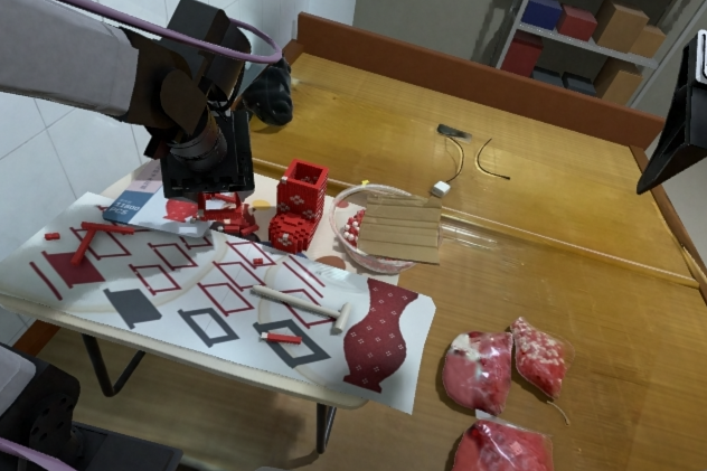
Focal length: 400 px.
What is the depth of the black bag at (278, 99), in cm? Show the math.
Actual size ≈ 17.0 cm
Edges: (257, 78), (292, 114)
Apparent size = √((292 − 257)² + (114 − 78)²) = 50 px
Distance from the camera = focal length × actual size / apparent size = 400 × 17.0 / 50 = 136.0 cm
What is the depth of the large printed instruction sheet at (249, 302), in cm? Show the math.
Actual size ≈ 55.0 cm
Edges: (29, 238), (421, 353)
Apparent size = √((421 − 29)² + (353 − 238)²) = 409 px
Distance from the camera = focal length × actual size / apparent size = 400 × 55.0 / 409 = 53.8 cm
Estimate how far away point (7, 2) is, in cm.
19.0
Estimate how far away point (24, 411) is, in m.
0.280
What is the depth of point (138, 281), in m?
0.522
